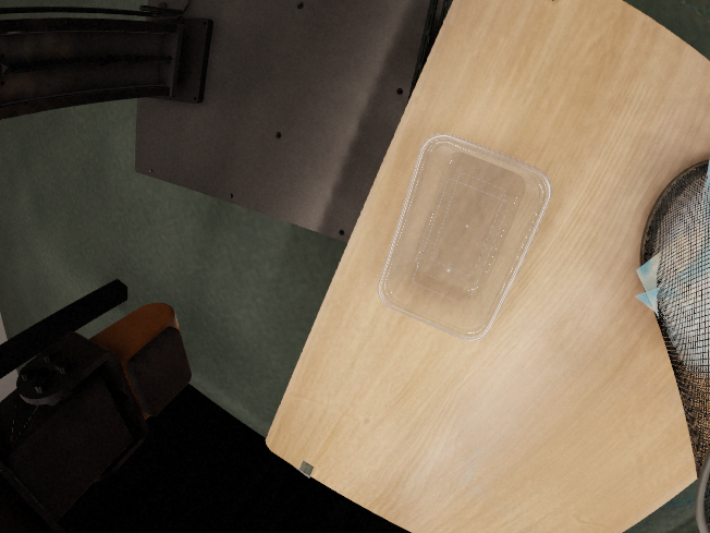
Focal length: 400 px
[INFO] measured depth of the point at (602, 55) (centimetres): 28
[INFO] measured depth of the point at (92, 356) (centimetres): 9
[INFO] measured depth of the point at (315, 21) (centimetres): 57
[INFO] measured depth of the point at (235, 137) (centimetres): 70
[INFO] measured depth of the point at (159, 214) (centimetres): 141
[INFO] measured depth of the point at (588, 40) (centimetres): 28
